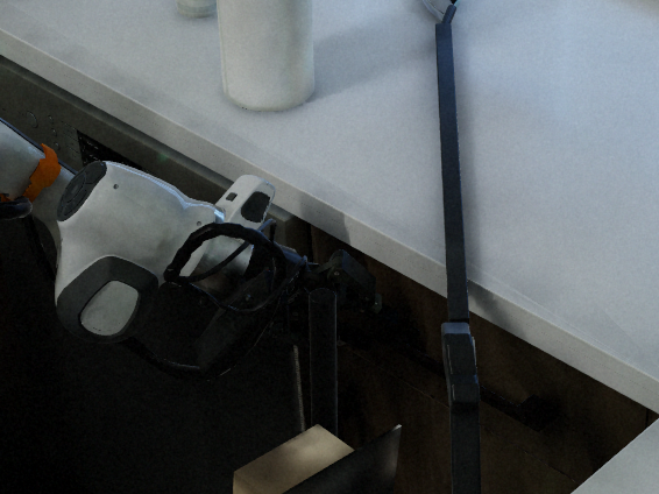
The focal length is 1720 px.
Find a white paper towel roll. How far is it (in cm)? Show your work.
Position in the image: (263, 8)
Edge pixels: (219, 30), (313, 27)
Span in pixels = sqrt((313 - 219)**2 + (30 - 27)**2) = 94 px
Actual span ~ 10.1 cm
Depth = focal length * actual span / span in pixels = 1720 * 10.1 / 94 = 184.8 cm
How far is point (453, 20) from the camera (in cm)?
204.5
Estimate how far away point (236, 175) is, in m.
1.849
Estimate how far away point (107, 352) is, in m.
2.254
